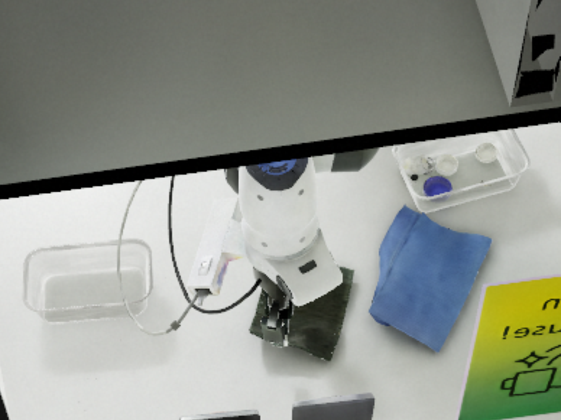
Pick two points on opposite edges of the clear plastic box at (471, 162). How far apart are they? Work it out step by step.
Physical size ≈ 17.4 cm
Edges: (404, 181), (523, 148)
Size in the image = sqrt((523 - 404)^2 + (181 - 148)^2) = 123 px
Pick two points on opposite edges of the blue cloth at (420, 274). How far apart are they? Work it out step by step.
Physical size ≈ 13.2 cm
Edges: (379, 255), (466, 296)
Size in the image = sqrt((466 - 379)^2 + (296 - 255)^2) = 96 px
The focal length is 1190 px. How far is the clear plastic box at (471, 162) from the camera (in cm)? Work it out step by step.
Depth = focal length * physical size / size in the image = 1190 * 17.4 / 123 = 168.3 cm
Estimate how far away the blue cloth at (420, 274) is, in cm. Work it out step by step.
Depth = focal length * physical size / size in the image = 1190 * 13.2 / 96 = 163.6 cm
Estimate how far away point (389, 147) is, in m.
1.754
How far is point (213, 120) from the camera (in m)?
0.929
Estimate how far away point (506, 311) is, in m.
1.151
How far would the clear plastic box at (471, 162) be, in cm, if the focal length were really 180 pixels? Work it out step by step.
Depth = focal length * physical size / size in the image = 180 * 17.4 / 123 = 25.5 cm
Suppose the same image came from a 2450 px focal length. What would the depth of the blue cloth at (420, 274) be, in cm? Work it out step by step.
Depth = focal length * physical size / size in the image = 2450 * 13.2 / 96 = 336.9 cm
